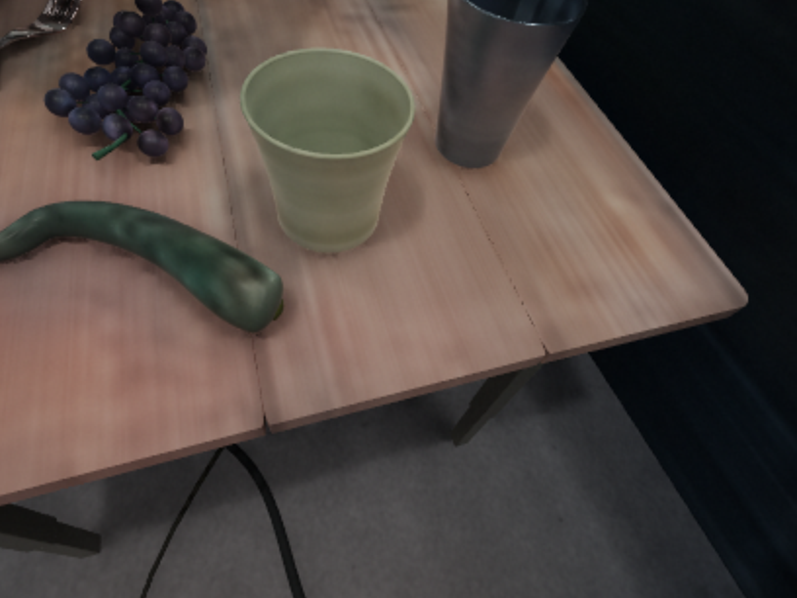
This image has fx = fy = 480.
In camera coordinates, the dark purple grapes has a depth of eleven inches.
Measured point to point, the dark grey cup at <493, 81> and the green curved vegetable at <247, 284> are seven inches apart.
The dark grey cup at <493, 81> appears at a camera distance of ten inches.
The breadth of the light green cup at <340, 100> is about three inches.
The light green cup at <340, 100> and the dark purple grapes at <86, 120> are six inches apart.
